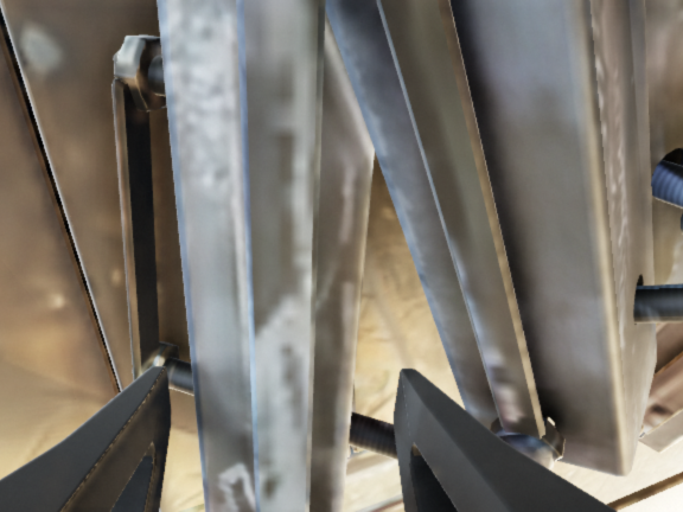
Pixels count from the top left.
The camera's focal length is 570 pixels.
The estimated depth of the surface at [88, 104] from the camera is 0.113 metres.
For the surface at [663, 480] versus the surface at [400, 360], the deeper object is the surface at [663, 480].
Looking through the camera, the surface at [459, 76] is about 0.072 metres away.
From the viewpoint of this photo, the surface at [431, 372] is 0.191 metres away.
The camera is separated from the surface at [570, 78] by 0.071 metres.
